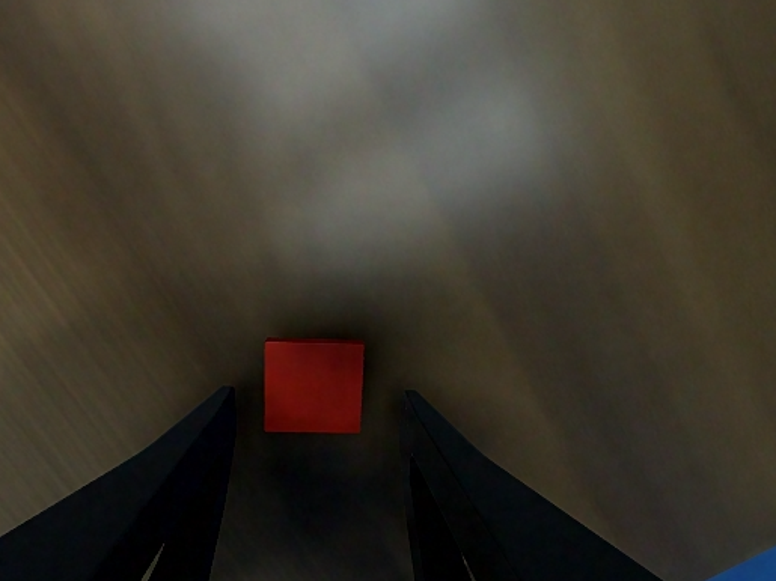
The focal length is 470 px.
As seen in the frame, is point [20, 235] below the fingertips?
No.
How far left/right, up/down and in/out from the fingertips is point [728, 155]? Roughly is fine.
Right by 10 centimetres, up by 5 centimetres and forward by 3 centimetres.
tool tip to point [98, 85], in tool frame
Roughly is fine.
Left by 5 centimetres, up by 7 centimetres and forward by 3 centimetres.
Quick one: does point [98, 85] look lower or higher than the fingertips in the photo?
Higher.
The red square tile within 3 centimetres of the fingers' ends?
Yes.
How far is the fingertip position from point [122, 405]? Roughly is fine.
6 centimetres.
